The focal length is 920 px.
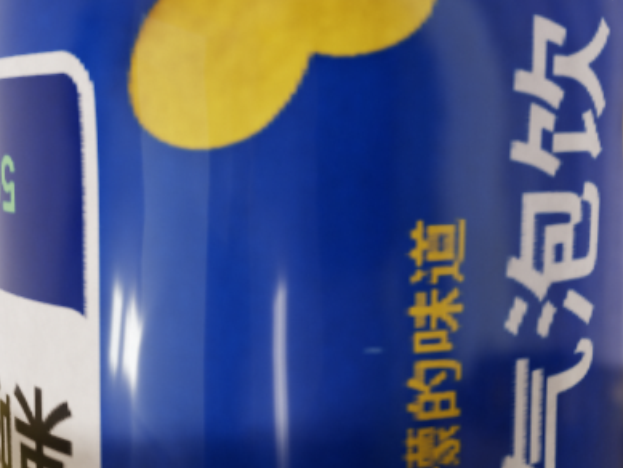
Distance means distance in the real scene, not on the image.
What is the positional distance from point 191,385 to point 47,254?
0.047 ft

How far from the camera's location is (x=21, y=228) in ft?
0.22

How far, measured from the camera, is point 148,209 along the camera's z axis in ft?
0.19

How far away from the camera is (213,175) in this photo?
0.06m

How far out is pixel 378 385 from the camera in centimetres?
5.8

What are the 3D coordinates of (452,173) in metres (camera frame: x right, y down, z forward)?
(0.009, -0.004, 0.057)

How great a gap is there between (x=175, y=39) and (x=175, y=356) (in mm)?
20

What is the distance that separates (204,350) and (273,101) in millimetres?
16

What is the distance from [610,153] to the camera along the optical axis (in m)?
0.07

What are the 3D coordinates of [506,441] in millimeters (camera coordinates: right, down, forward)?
(13, 14, 61)

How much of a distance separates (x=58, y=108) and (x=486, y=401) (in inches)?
1.35

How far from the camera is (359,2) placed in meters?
0.05

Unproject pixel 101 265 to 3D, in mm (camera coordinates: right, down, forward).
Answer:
(-14, 2, 60)

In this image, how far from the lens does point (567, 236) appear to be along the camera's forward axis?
0.06 m

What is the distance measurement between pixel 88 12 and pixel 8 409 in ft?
0.10

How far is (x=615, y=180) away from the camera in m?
0.07

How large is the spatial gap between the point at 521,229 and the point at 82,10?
3.2 centimetres

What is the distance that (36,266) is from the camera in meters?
0.07
